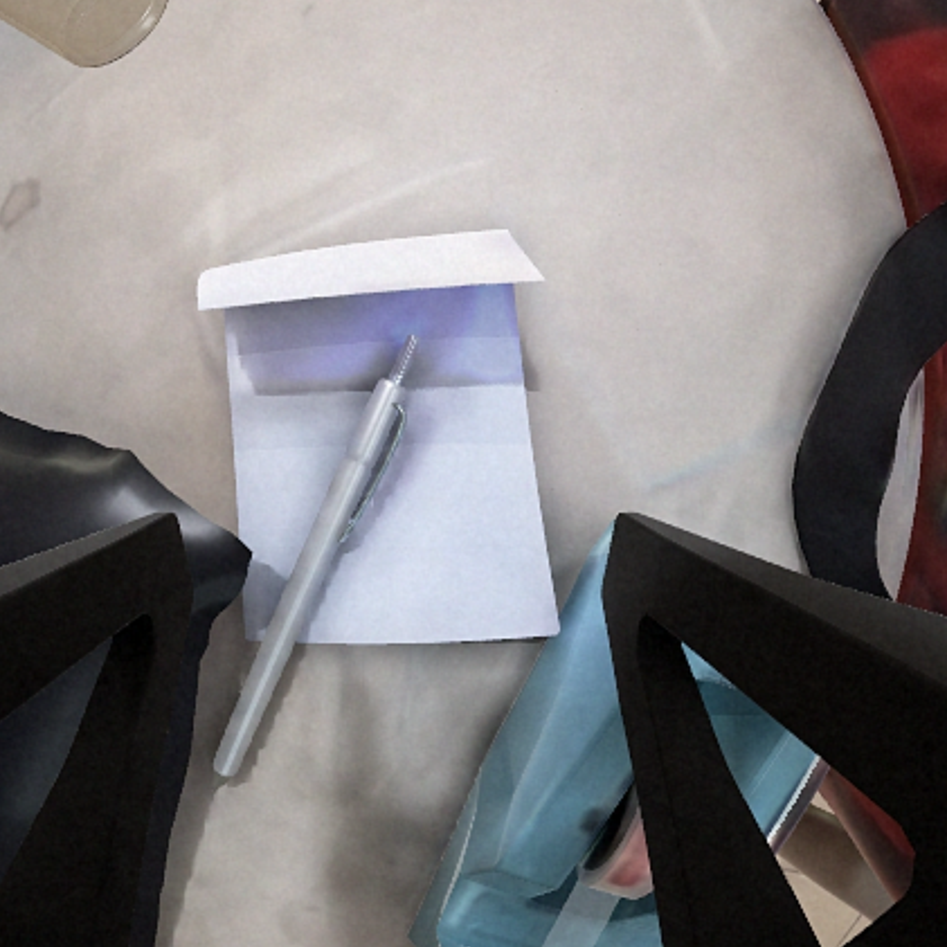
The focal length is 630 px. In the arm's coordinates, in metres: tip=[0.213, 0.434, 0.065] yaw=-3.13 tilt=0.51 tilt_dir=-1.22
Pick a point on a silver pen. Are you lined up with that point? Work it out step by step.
Silver pen: at (331, 509)
Going straight down, the gripper lands at: (460, 505)
Gap right in the image ≈ -0.034 m
Gap up in the image ≈ -0.001 m
Image right, in the arm's axes = (cos(yaw), sin(yaw)) = (cos(-3.13), sin(-3.13)) = (-1.000, -0.012)
Image up, in the arm's axes = (-sin(yaw), cos(yaw)) = (0.012, -1.000)
Move = gap right * image right + gap up * image up = -0.034 * (-1.000, -0.012) + (-0.001) * (0.012, -1.000) = (0.034, 0.001) m
Target = tip + move = (0.213, 0.434) + (0.034, 0.001) = (0.247, 0.435) m
Distance to move = sqrt(0.034^2 + 0.001^2) = 0.034 m
Lined up (within 0.02 m)? 0.034 >= 0.02, so no
